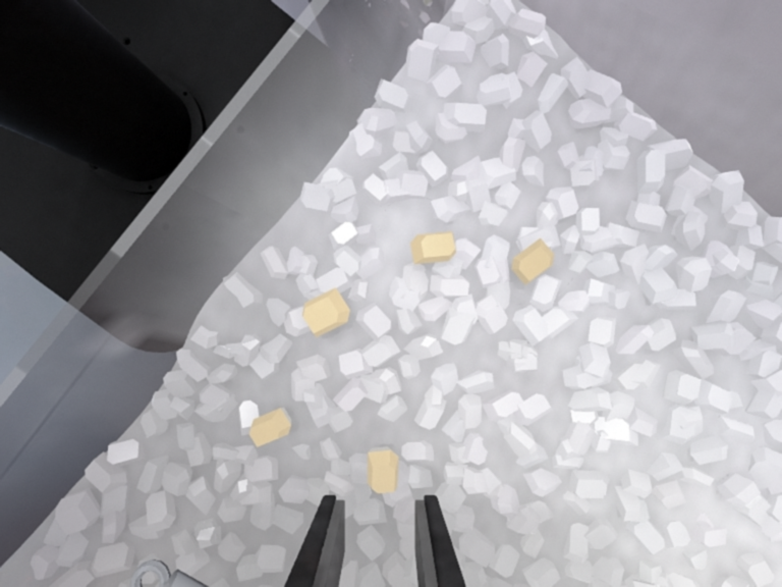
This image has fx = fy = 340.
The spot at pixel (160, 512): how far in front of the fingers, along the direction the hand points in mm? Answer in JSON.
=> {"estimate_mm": 29}
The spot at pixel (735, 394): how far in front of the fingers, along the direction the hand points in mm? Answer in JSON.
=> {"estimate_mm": 23}
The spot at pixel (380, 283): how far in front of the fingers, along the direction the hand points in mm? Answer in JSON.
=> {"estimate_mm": 30}
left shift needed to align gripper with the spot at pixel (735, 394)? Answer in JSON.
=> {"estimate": false}
